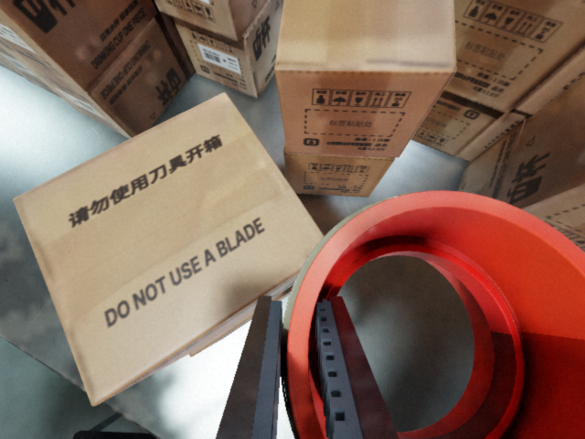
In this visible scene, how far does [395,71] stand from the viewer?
0.186 m

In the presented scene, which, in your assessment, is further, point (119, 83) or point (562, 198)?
point (119, 83)

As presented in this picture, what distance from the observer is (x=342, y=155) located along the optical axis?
299 millimetres

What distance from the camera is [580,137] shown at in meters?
0.216

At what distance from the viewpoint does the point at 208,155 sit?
166 mm

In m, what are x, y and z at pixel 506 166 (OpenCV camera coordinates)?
(0.251, -0.062, 0.309)

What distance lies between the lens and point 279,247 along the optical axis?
0.493 feet

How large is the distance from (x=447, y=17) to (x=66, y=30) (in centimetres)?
37.5

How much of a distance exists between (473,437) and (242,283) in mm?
109

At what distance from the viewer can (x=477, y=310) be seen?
10.4cm

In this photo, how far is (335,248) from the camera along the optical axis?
0.064 meters

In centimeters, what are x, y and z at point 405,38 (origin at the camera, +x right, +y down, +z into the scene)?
(8.2, -13.1, 19.2)

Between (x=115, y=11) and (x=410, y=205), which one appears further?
(x=115, y=11)

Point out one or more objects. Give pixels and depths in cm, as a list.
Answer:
- small brown box (348,171): 33.5 cm

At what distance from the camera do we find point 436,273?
38.2cm

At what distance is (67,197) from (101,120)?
13.86 inches

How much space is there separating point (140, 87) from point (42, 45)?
0.427ft

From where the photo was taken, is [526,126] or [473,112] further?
[473,112]
